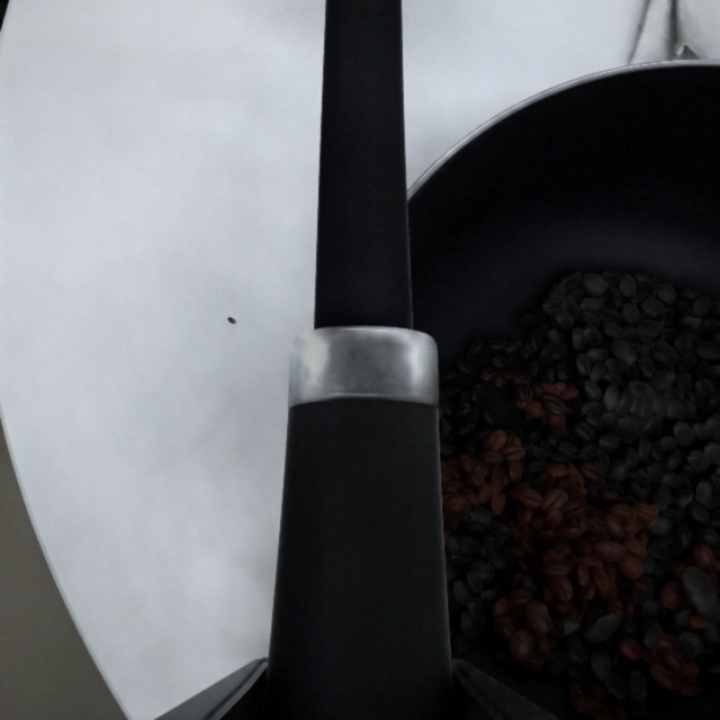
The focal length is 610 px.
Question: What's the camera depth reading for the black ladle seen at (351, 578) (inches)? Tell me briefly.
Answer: Around 3.2 inches.

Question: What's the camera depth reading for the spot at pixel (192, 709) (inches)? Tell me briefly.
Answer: Around 2.5 inches.

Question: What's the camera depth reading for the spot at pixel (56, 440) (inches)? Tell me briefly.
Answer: Around 10.7 inches.

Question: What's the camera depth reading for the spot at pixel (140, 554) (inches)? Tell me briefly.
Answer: Around 10.4 inches.

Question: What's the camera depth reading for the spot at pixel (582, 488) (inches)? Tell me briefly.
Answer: Around 10.2 inches.

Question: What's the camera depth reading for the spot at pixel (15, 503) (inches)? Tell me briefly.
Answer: Around 38.5 inches.

